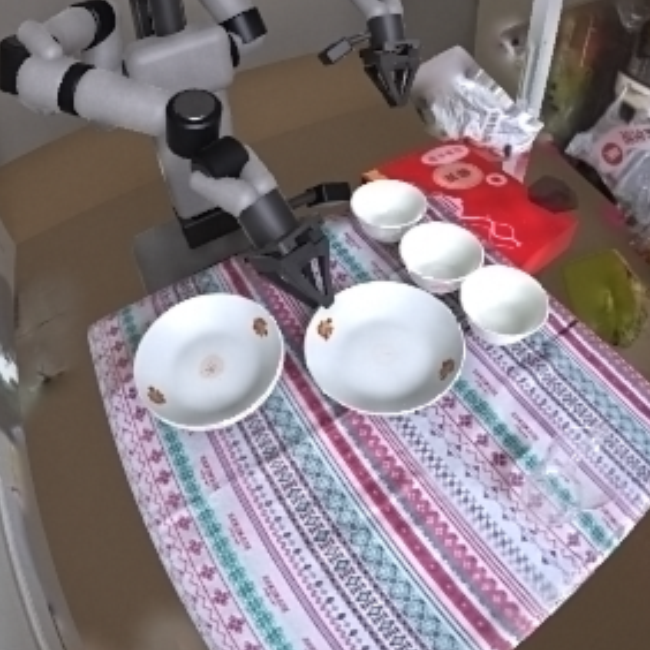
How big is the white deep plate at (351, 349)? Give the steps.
Physical span ≈ 17.8 cm
Opposite edges: (304, 348), (465, 348)
Span in pixels = 465 − 304 = 161 px
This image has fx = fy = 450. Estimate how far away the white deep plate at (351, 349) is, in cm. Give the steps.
Depth = focal length × physical span / span in pixels = 450 × 17.8 / 161 = 49.8 cm
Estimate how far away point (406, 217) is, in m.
0.663
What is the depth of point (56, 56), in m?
0.383
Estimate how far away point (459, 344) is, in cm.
49.1
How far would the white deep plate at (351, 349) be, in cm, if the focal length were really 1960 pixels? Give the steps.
Depth = focal length × physical span / span in pixels = 1960 × 17.8 / 161 = 216.7 cm
